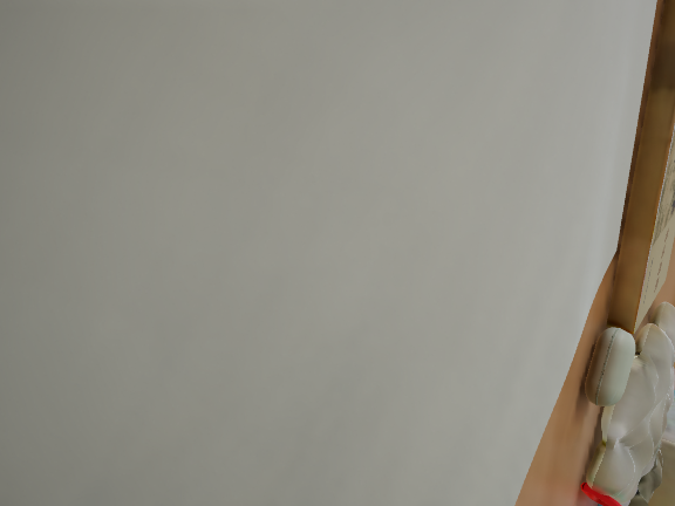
Question: What side-to-side motion aligns the claw with the pale earbud case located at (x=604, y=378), in centimeters?
Answer: Right: 10.8 centimetres.

Question: what is distance of the pale earbud case to the camera
(in centimeters)
Answer: 52.3 centimetres.

